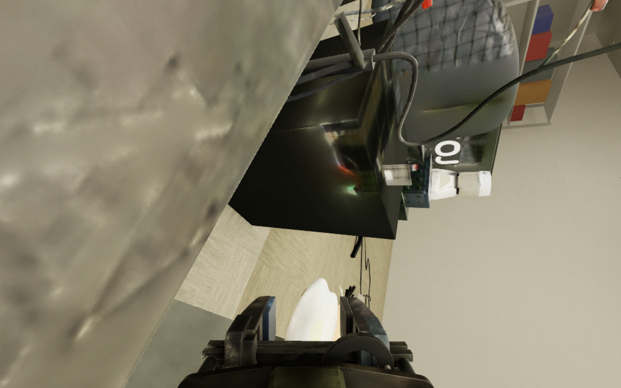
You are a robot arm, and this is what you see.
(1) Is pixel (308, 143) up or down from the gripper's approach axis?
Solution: up
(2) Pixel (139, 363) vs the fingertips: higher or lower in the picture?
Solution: lower
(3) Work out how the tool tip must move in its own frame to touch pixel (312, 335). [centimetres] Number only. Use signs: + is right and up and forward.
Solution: 0.3, -2.1, 1.1
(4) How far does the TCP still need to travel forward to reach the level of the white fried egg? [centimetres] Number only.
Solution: 0.7
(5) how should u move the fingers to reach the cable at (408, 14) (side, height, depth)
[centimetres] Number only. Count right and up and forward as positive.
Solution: 8.5, 23.1, 4.8
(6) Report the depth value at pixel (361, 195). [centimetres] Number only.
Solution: 55.2
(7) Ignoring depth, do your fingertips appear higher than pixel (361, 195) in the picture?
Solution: no
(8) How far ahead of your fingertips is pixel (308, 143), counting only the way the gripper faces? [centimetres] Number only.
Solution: 30.1
